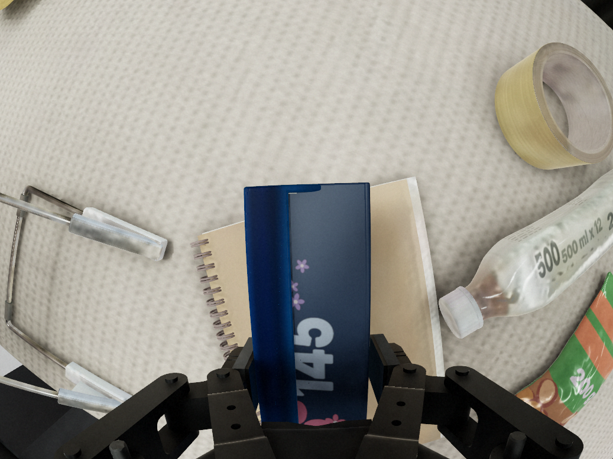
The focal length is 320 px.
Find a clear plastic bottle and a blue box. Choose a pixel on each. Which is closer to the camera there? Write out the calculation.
Clear plastic bottle: at (599, 220), depth ≈ 16.6 cm
Blue box: at (292, 245), depth ≈ 12.0 cm
Depths: 12.0 < 16.6
Closer to the camera: blue box
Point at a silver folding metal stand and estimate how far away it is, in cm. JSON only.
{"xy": [90, 224], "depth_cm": 17.0}
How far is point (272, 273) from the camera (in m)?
0.119
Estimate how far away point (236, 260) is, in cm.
20.3
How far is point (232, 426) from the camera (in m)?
0.071
